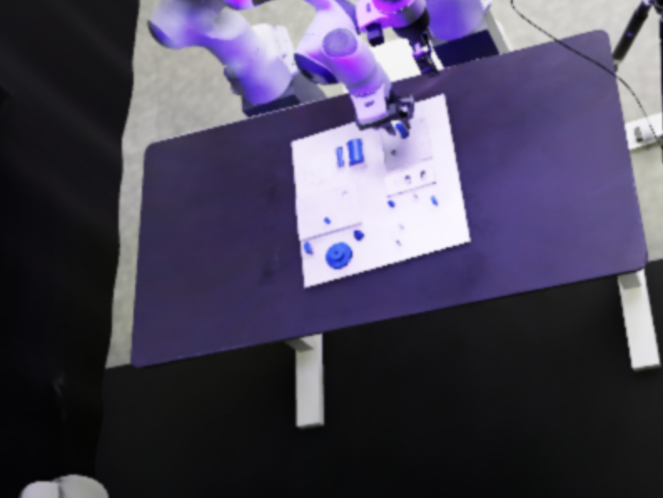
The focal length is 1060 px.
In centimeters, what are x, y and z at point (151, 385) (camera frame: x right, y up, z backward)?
(-54.7, -41.5, -334.4)

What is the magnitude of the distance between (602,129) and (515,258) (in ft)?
1.113

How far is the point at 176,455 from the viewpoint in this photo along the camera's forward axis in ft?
10.523

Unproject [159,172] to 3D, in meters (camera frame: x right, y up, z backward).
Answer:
(-0.420, 0.188, -2.672)

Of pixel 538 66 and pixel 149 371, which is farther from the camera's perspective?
pixel 149 371

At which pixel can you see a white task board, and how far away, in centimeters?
(420, 224), 230.1 centimeters

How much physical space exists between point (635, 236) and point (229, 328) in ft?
3.002

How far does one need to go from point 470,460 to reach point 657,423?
0.505 metres

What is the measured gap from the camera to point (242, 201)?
2.532 meters

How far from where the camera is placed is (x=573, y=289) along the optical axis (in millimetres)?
2893

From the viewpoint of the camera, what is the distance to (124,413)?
10.964ft

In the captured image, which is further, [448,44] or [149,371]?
[149,371]

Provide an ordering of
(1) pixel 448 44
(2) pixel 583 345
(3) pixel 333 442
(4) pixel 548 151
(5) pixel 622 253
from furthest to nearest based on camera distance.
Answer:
(3) pixel 333 442 → (2) pixel 583 345 → (1) pixel 448 44 → (4) pixel 548 151 → (5) pixel 622 253

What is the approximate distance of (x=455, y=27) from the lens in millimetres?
2443

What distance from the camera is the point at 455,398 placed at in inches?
114.69

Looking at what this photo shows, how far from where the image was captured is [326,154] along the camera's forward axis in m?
2.479

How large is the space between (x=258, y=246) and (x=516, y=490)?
0.949 meters

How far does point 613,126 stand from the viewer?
2209 millimetres
